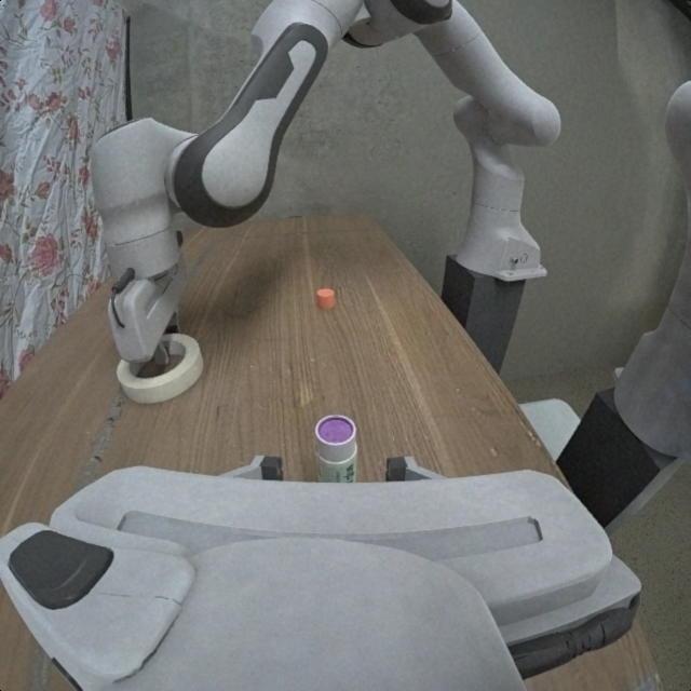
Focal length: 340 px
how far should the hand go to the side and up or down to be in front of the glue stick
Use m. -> Jog 0.002 meters to the left and 0.004 meters up.
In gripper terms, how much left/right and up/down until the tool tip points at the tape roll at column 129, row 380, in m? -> 0.249 meters to the left and 0.016 meters up, then it's aligned.
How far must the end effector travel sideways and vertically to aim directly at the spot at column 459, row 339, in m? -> Slide 0.165 meters to the right and 0.057 meters up.
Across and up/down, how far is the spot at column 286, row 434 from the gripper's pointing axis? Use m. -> In the gripper's frame, pointing the fingers straight at the spot at column 286, row 434 calls for a shift of 0.051 meters to the left and 0.026 meters down.
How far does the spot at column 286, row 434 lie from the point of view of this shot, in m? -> Close to 0.314 meters.
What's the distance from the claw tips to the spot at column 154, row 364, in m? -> approx 0.337 meters
